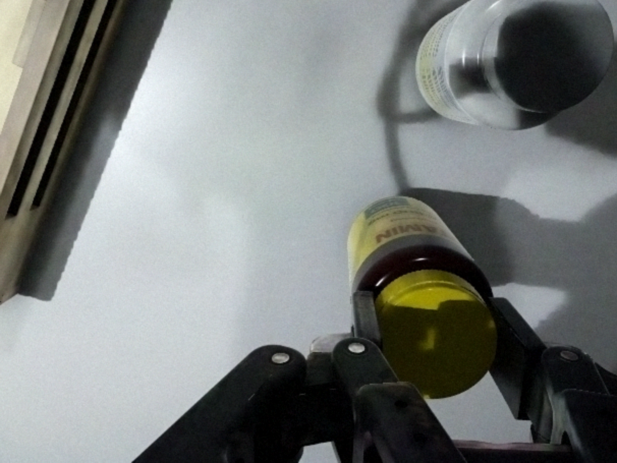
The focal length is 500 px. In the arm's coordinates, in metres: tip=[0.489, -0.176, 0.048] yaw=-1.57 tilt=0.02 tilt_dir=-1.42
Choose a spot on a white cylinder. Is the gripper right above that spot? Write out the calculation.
White cylinder: pixel (554, 56)
Going straight down, the gripper lands at: (402, 269)
Error right in the picture ≈ 0.039 m
Error up in the picture ≈ 0.089 m
Picture right, in the arm's axes = (cos(yaw), sin(yaw)) = (cos(-1.57), sin(-1.57)) = (0.001, -1.000)
Picture up, in the arm's axes = (-sin(yaw), cos(yaw)) = (1.000, 0.001)
Move = error right * picture right + error up * picture up = 0.039 * (0.001, -1.000) + 0.089 * (1.000, 0.001) = (0.089, -0.039) m
New position = tip + move = (0.489, -0.176) + (0.089, -0.039) = (0.578, -0.215) m
Length of the move = sqrt(0.089^2 + (-0.039)^2) = 0.097 m
Lined up (within 0.02 m)? 0.097 >= 0.02, so no
